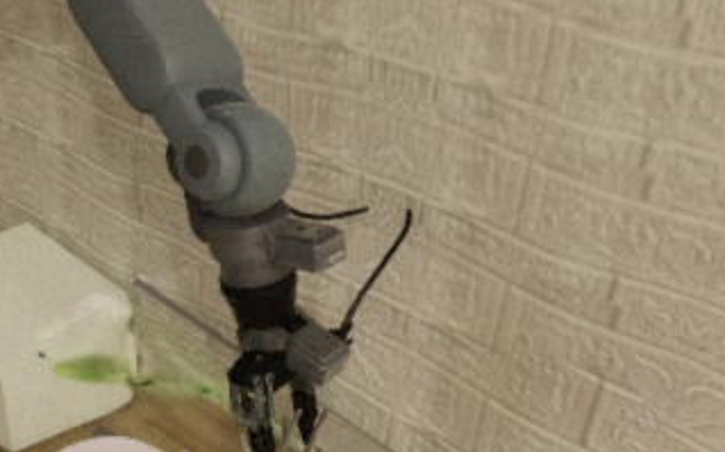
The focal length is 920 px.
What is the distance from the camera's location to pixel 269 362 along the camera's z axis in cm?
81.8

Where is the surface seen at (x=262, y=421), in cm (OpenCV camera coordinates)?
(-9.2, 17.7, 82.3)

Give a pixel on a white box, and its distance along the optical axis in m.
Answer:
(30,337), 1.116 m

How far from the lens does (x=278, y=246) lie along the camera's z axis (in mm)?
757

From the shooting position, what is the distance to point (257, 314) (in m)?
0.791

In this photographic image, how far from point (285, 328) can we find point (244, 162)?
16.5 cm

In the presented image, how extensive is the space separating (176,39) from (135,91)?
2.19 inches

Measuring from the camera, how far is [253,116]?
74.3 cm

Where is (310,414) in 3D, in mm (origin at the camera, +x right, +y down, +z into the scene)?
(-52, 182, 879)

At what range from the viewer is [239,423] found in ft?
2.692

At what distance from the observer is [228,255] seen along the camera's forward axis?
30.23 inches

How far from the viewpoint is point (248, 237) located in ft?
2.490

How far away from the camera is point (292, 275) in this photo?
79.7 centimetres

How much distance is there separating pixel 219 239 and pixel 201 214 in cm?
4.7

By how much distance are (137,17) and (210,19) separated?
0.246 feet
